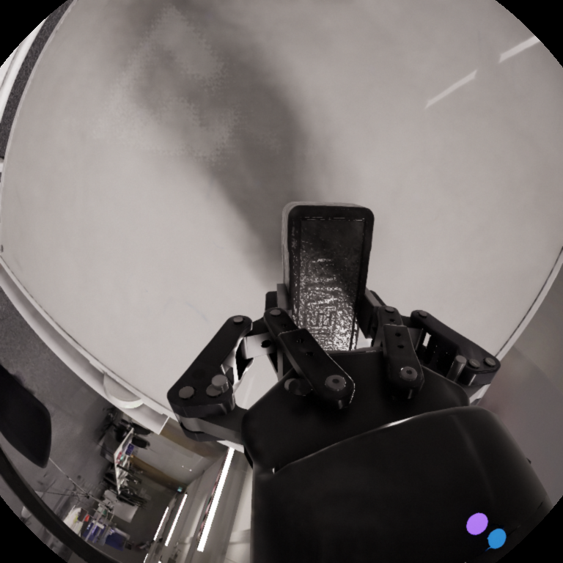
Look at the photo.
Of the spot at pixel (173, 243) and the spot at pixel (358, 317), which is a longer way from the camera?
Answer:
spot at pixel (173, 243)
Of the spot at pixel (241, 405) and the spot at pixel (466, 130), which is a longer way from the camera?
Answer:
spot at pixel (241, 405)
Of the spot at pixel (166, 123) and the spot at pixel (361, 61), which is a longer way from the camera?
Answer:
spot at pixel (166, 123)
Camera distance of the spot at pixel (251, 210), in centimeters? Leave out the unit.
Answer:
20.7
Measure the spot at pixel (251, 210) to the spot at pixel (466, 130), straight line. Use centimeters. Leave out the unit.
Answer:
22.7
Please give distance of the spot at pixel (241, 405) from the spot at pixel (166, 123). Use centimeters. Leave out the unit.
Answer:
34.1
